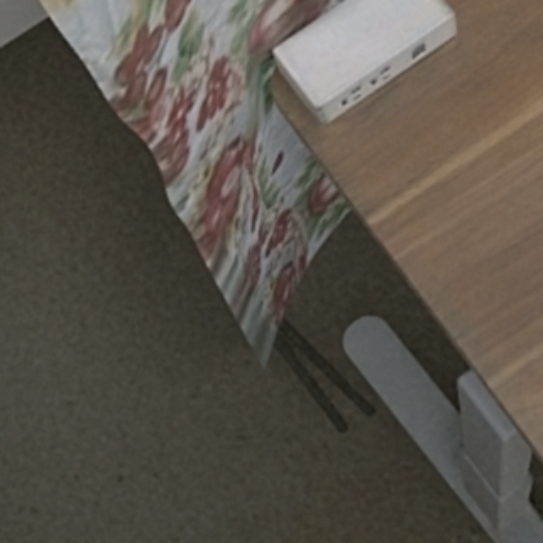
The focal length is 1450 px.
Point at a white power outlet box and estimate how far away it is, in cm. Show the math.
Location: (366, 26)
Edge pixels: (340, 3), (392, 79)
Size in pixels = sqrt((392 - 340)^2 + (79 - 3)^2) = 92 px
True size: about 7.9 cm
Distance from the camera = focal length * true size / size in pixels = 1450 * 7.9 / 92 = 124.5 cm
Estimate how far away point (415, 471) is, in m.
2.021
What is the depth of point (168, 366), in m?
2.112
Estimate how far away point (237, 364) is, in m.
2.100
